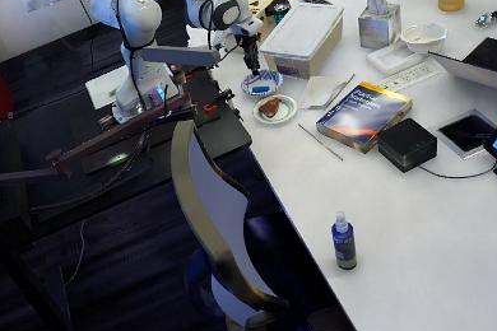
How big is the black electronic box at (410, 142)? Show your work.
Physical size ~ 14.1 cm
Endpoints: (385, 156), (430, 132)
Size in the image = sqrt((430 - 385)**2 + (156 - 132)**2) = 51 px
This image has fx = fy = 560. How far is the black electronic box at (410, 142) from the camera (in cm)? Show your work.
Distance from the camera = focal length * physical size / size in the image = 560 * 14.1 / 51 = 154.8 cm
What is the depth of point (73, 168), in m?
1.768
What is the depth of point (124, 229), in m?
2.730
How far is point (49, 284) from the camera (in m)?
2.480
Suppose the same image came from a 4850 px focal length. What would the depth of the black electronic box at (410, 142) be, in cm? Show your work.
Distance from the camera = focal length * physical size / size in the image = 4850 * 14.1 / 51 = 1340.9 cm
